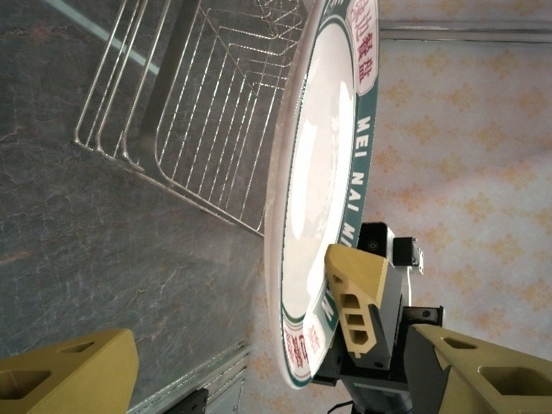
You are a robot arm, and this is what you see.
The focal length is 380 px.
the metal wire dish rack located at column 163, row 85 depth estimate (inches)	9.9
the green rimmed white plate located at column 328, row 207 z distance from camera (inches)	8.3
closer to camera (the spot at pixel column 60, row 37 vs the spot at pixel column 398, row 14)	spot at pixel column 60, row 37
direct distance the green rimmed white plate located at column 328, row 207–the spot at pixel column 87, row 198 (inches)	9.5
